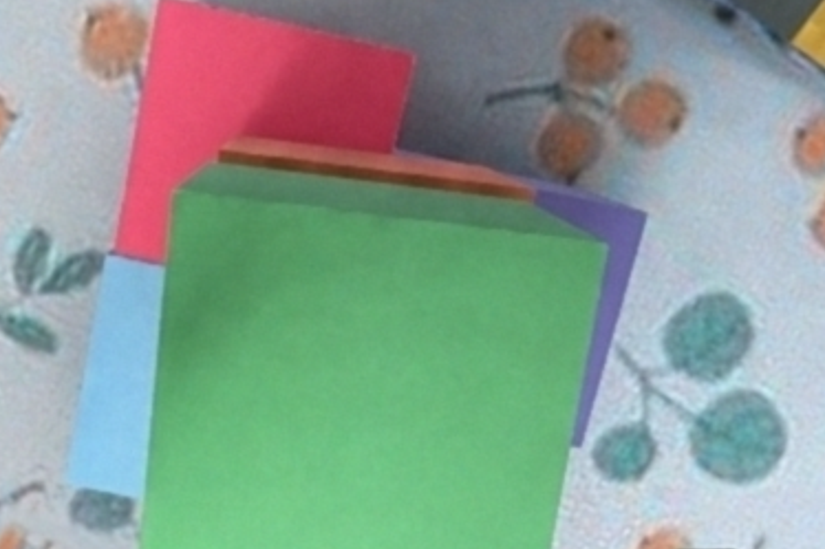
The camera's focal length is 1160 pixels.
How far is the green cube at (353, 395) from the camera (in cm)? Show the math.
Physical size ≈ 7.1 cm
Edges: (154, 373), (575, 420)
Size in pixels = √((575 - 154)² + (420 - 373)²) = 424 px
Depth = focal length × physical size / size in pixels = 1160 × 7.1 / 424 = 19.4 cm
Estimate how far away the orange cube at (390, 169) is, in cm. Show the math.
Physical size ≈ 6.9 cm
Edges: (223, 147), (533, 188)
Size in pixels = √((533 - 223)² + (188 - 147)²) = 313 px
Depth = focal length × physical size / size in pixels = 1160 × 6.9 / 313 = 25.6 cm
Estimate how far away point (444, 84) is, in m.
0.382
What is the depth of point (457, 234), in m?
0.186
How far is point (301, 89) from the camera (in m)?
0.314
